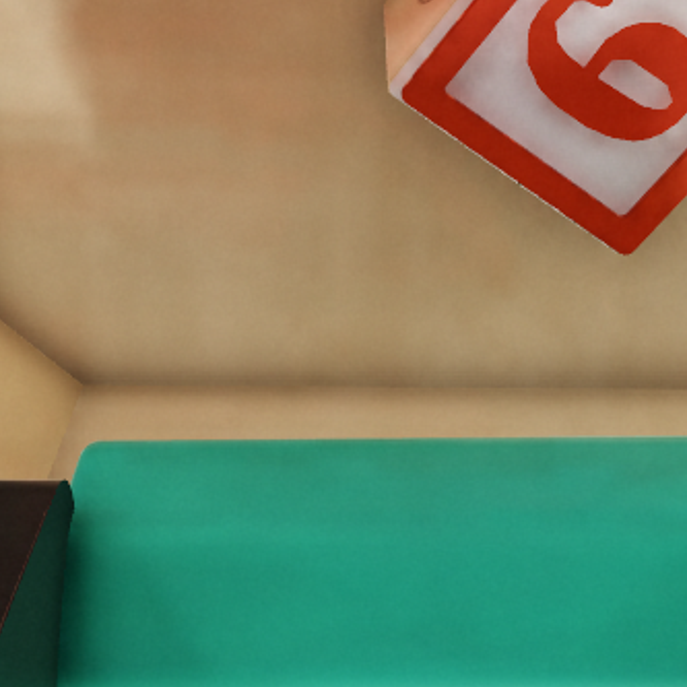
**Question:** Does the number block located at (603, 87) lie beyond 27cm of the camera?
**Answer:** No

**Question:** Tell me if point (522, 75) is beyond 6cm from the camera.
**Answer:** Yes

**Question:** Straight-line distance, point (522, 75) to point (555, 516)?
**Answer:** The estimated distance from point (555, 516) to point (522, 75) is 4.4cm.

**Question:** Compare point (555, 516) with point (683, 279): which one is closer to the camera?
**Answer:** When point (555, 516) and point (683, 279) are compared by distance to the camera, the closer is point (555, 516).

